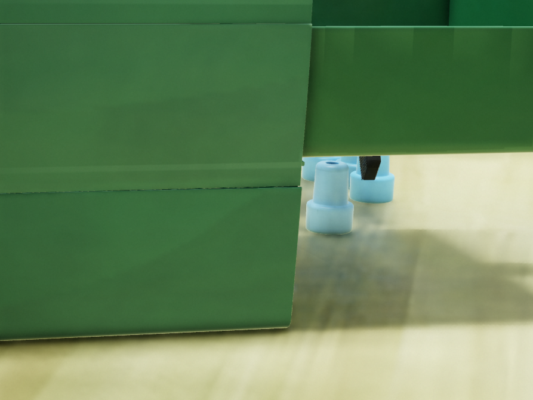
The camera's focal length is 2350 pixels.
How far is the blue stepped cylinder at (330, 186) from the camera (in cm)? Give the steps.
Real size ≈ 4.2 cm
Opposite edges: (328, 234), (332, 160)
Size in pixels = √((332 − 328)² + (234 − 160)²) = 74 px
Distance from the camera = focal length × real size ÷ size in pixels = 2350 × 4.2 ÷ 74 = 133.4 cm
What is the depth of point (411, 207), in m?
1.383
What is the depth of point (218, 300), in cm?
108.4
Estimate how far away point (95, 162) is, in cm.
105.0
